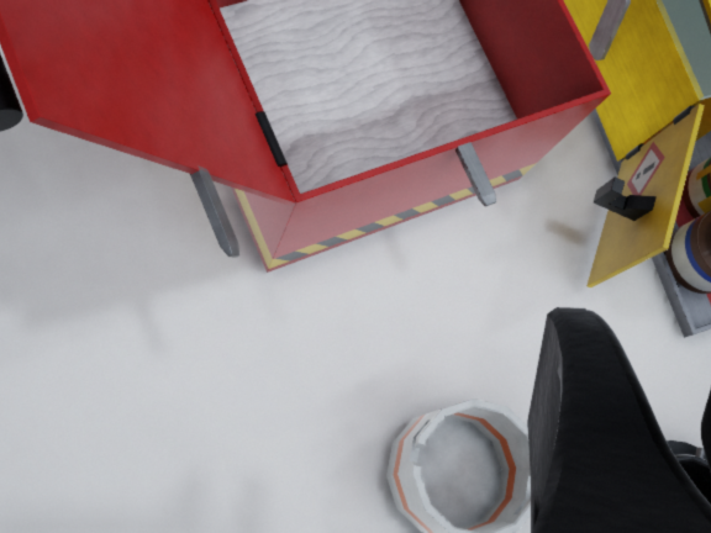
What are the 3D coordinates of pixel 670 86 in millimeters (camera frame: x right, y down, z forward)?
(163, -93, 433)

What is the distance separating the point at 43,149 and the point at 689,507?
41.2cm

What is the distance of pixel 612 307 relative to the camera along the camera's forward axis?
1.551ft

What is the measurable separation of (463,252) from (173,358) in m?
0.165

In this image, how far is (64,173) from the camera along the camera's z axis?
42.8cm

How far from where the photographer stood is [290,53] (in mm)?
436

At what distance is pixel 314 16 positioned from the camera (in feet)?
1.459

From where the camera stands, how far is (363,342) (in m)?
0.437

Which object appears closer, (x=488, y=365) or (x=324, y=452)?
(x=324, y=452)

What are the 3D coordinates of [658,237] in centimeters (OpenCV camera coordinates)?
(14.3, -1.4, 39.7)

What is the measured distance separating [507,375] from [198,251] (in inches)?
6.93

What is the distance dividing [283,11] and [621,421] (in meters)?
0.393

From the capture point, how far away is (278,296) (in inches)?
17.08

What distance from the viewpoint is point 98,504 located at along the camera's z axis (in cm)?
39.0

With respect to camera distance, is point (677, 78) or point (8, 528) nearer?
point (8, 528)

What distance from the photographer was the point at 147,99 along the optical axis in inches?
9.59

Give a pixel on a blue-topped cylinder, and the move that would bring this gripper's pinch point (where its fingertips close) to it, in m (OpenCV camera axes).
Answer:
(694, 249), offset (0.142, -0.026, 0.333)

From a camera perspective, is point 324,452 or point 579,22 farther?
point 579,22
